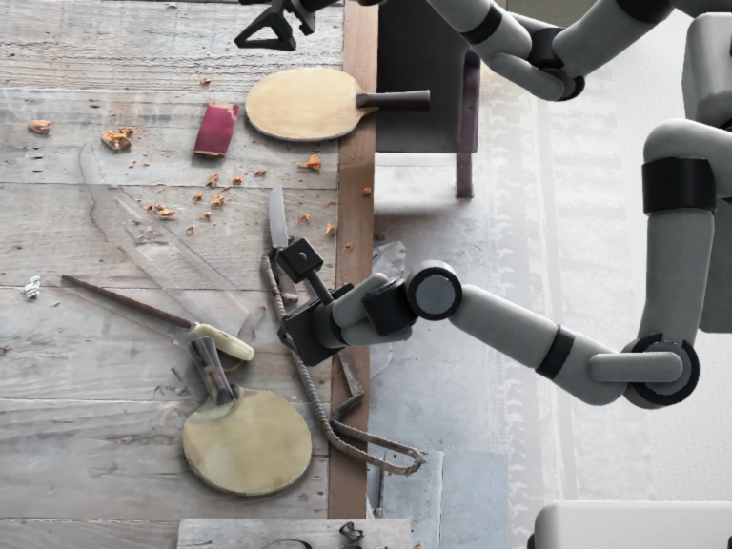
How far apart are the small orange scrap at (120, 143) and the kitchen knife at (274, 215) in real space, point to point? -> About 0.26 m
So is the flat maroon block at (214, 123) further from the camera than 2 m, would you say? Reply YES or NO. -> YES
Measure the table tennis paddle at (294, 100) to the flat maroon block at (214, 123), straight line. -> About 0.12 m
